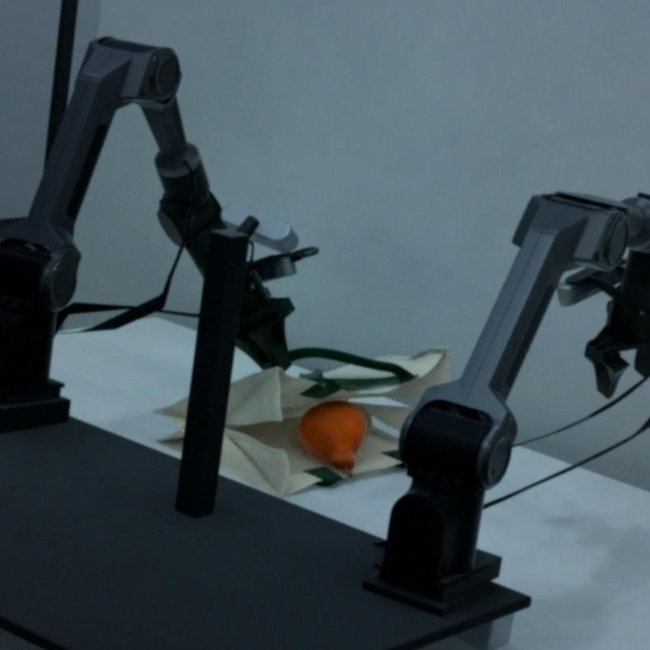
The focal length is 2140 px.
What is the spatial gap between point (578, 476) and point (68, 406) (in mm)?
722

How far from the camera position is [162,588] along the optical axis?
1996 mm

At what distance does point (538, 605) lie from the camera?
231.4 centimetres

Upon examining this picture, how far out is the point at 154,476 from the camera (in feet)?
7.59

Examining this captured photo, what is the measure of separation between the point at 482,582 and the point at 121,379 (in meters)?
0.97

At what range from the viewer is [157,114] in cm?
256.6

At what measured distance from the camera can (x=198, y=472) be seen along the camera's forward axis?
2185 mm

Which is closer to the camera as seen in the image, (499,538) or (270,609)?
(270,609)

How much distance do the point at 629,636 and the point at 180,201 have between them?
0.80m

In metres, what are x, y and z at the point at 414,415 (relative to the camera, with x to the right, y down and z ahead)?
(0.086, 0.087, 2.054)

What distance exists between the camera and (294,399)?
263.1 centimetres

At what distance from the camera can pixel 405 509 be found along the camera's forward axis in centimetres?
203.4

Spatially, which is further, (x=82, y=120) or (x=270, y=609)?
(x=82, y=120)

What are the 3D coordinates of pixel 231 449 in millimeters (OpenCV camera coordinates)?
(-116, 155, 2654)

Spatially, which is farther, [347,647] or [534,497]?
[534,497]

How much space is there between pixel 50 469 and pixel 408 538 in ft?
1.42

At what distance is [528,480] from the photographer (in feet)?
9.04
